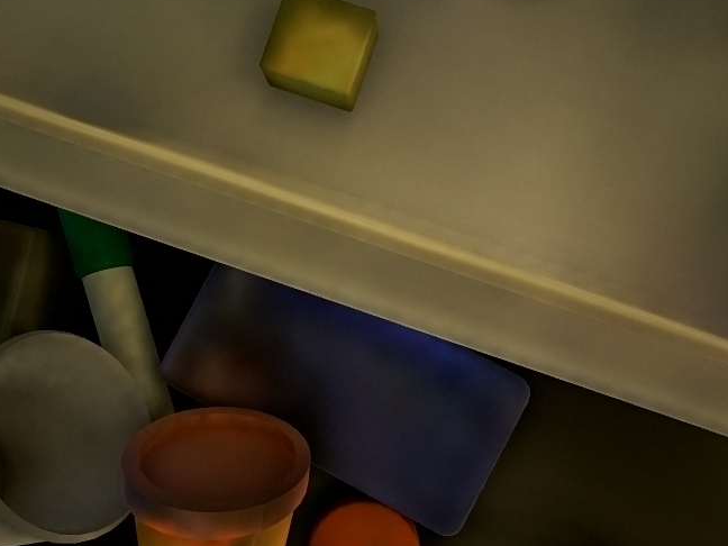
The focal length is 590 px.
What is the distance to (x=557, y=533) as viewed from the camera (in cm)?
19.1

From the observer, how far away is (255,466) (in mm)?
159

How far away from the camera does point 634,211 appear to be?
0.633 ft

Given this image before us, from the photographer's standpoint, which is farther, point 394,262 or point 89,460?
point 89,460

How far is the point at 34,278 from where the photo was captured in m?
0.186

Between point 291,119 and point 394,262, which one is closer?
point 394,262

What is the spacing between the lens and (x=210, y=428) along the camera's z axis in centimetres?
17.4

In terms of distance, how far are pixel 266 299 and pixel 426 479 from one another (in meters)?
0.074

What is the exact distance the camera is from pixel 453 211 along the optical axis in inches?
7.64

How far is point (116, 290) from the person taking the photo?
0.186 meters

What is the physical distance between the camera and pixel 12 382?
0.580 feet

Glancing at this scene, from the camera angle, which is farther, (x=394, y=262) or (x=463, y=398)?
(x=463, y=398)

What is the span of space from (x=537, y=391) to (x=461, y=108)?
98mm

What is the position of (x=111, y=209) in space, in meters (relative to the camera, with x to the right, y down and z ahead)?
(-0.043, -0.011, 0.102)

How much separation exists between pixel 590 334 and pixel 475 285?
0.068 feet

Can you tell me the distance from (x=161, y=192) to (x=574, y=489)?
162 millimetres

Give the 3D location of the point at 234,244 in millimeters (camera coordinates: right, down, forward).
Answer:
(-22, -5, 101)
